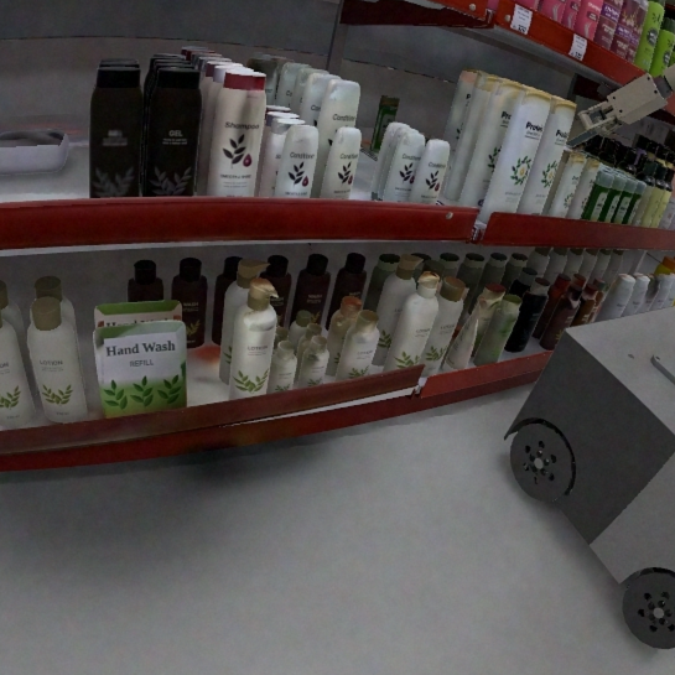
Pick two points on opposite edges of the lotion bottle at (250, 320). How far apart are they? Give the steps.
Actual span: about 19.5 cm
Opposite edges: (244, 397), (256, 260)
Span in pixels = sqrt((256 - 244)^2 + (397 - 260)^2) = 138 px
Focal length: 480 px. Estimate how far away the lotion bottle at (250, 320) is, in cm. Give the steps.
Depth = focal length * actual span / span in pixels = 480 * 19.5 / 138 = 67.8 cm
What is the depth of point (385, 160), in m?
0.643
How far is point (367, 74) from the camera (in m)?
1.072
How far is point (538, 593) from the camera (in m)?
0.573
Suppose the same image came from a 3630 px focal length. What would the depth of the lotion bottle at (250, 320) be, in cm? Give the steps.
Depth = focal length * actual span / span in pixels = 3630 * 19.5 / 138 = 512.9 cm
